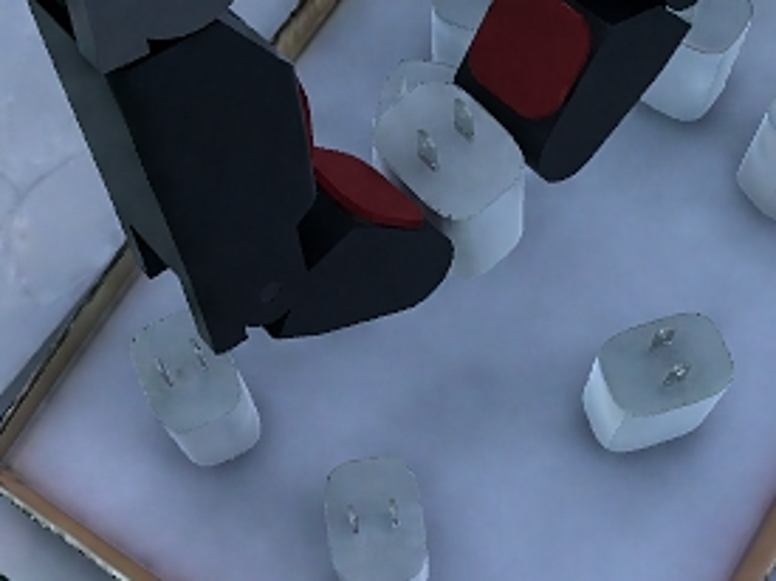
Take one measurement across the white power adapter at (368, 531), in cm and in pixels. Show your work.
Physical size ≈ 3.0 cm
Edge pixels: (327, 538), (423, 524)
Size in pixels = sqrt((423 - 327)^2 + (538 - 524)^2) = 97 px
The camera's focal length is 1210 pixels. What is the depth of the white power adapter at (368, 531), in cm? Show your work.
Distance = focal length * physical size / size in pixels = 1210 * 3.0 / 97 = 37.4 cm
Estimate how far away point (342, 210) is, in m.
0.297
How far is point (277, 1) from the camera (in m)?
0.496
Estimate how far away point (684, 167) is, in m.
0.458
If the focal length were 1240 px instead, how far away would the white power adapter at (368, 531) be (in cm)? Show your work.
Distance = focal length * physical size / size in pixels = 1240 * 3.0 / 97 = 38.4 cm
